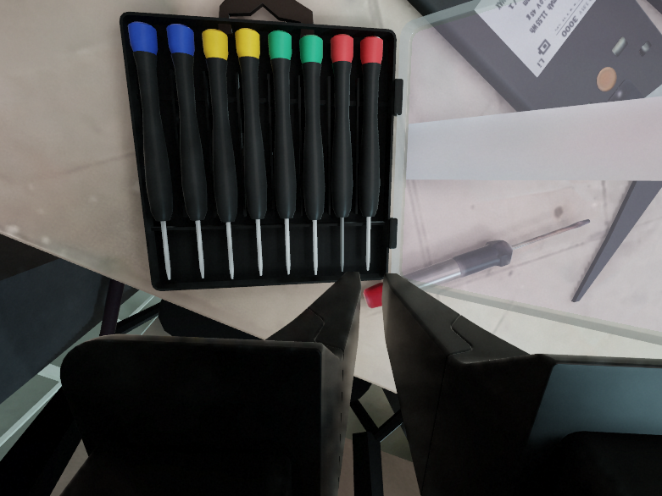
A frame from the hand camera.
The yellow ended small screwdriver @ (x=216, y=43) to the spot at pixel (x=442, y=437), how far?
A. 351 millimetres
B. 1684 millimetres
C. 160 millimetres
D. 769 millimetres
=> C
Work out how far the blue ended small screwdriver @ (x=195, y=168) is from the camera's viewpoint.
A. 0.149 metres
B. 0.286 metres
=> A
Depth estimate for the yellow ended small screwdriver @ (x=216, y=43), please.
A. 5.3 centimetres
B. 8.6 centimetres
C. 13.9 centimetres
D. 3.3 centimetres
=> C
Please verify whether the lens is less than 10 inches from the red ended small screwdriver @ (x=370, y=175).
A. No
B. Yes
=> B
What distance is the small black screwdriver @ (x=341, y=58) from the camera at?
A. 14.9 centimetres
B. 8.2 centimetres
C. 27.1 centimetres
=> A
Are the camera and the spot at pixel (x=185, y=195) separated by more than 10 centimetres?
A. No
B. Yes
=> B
